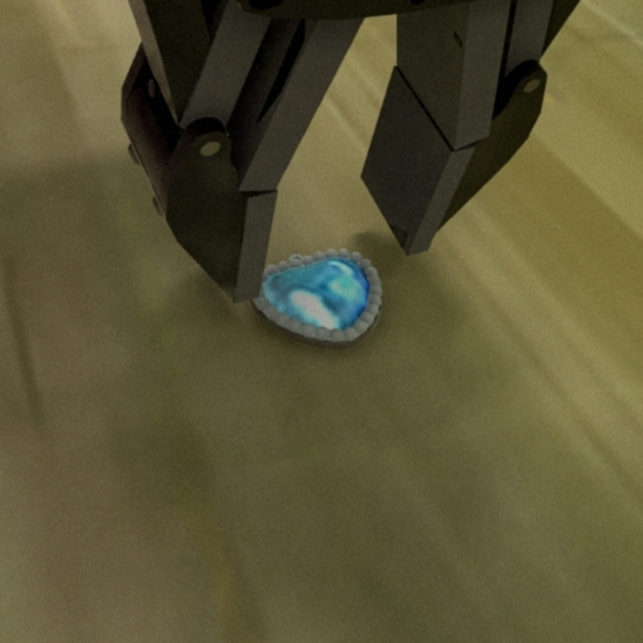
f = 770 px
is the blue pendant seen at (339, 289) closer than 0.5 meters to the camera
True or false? True
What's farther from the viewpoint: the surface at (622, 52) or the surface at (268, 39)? The surface at (622, 52)
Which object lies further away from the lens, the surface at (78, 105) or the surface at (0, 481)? The surface at (78, 105)
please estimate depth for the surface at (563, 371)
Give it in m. Roughly 0.184 meters
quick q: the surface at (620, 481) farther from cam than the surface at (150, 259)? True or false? False
